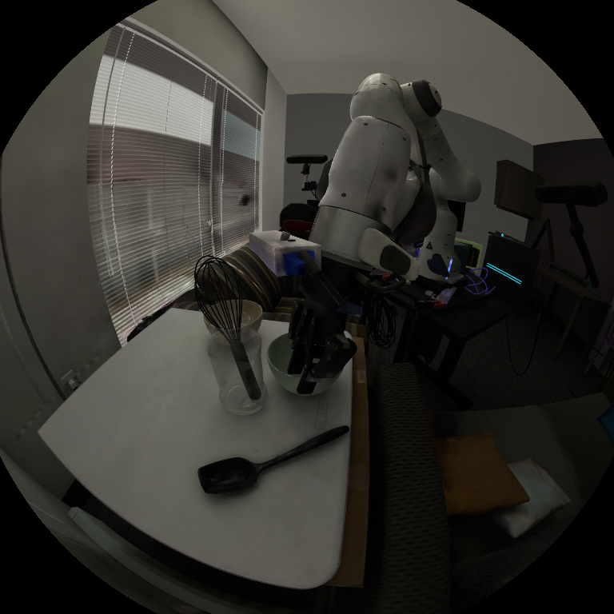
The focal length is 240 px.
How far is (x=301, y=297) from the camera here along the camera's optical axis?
1451 millimetres

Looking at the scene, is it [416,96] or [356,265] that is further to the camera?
[416,96]

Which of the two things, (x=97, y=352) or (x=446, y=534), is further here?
(x=97, y=352)

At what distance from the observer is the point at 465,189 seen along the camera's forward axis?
1.730 feet

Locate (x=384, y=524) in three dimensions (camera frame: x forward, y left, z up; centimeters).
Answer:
(24.3, -12.1, -34.0)

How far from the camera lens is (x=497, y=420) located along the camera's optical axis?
0.547 metres

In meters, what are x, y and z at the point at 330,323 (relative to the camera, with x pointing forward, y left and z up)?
(0.249, -0.025, -0.017)

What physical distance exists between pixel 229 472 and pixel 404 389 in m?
0.419

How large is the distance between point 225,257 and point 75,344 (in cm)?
79.4

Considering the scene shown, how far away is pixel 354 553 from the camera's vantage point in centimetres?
18.6

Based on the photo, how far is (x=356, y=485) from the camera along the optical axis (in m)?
0.290

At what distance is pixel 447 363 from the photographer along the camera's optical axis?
1.152 meters

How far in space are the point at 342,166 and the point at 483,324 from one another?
0.640m

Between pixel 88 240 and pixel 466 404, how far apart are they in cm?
198.1

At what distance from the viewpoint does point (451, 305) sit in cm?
64.3

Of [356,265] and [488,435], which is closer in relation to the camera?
[356,265]

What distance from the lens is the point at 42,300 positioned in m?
0.436

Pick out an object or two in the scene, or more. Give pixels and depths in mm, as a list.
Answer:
- black whisk (240, 306): 340 mm
- black spoon (241, 471): 271 mm
